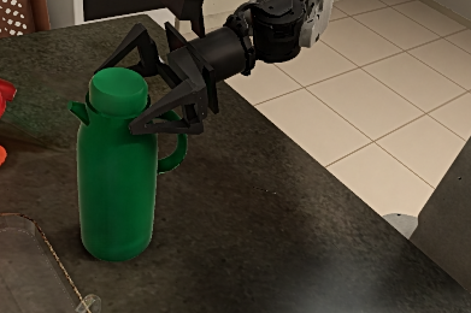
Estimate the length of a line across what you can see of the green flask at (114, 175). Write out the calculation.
Real size ~ 11.5 cm
Opposite edges: (77, 179), (173, 169)
Size in pixels = sqrt((173 - 77)**2 + (179 - 169)**2) = 97 px
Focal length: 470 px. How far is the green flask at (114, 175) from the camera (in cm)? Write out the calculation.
Distance from the camera = focal length * real size / size in pixels = 470 * 11.5 / 97 = 55.7 cm
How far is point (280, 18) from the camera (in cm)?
54.9
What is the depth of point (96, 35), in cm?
103.9
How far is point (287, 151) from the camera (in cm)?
88.6
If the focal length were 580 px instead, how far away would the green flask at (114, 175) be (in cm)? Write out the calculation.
Distance from the camera = focal length * real size / size in pixels = 580 * 11.5 / 97 = 68.8 cm
